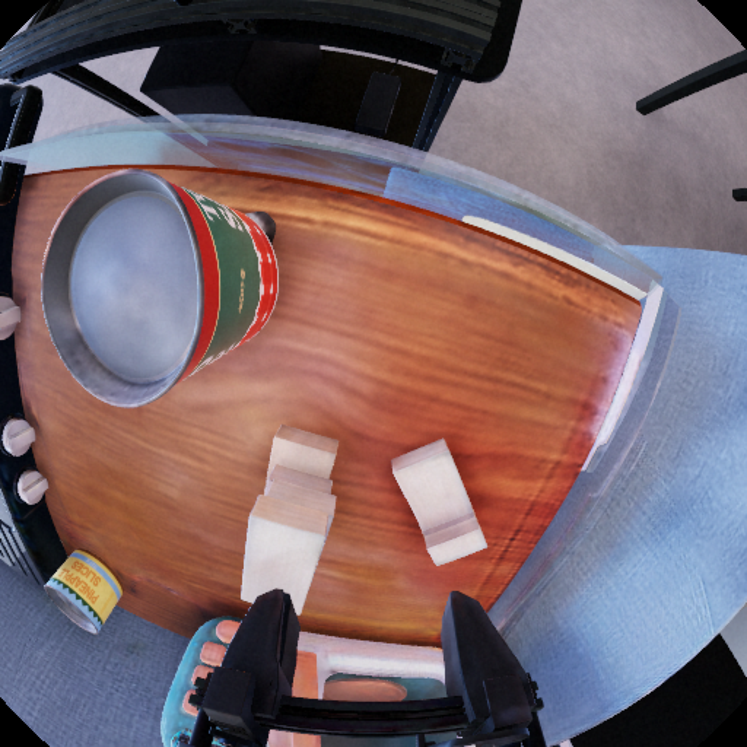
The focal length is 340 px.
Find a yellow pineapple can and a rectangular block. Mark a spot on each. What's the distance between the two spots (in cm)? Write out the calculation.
Yellow pineapple can: at (89, 598), depth ≈ 17.2 cm
Rectangular block: at (314, 451), depth ≈ 15.6 cm
Gap in the image plane ≈ 26.5 cm
Depth gap = 17.2 − 15.6 = 1.6 cm
Distance = √(gap in the image plane² + depth gap²) = √(26.5² + 1.6²) = 26.5 cm
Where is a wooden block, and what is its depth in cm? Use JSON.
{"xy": [451, 530], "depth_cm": 16.1}
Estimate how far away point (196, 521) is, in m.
0.19
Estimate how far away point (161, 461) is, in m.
0.18
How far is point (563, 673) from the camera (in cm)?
22.4
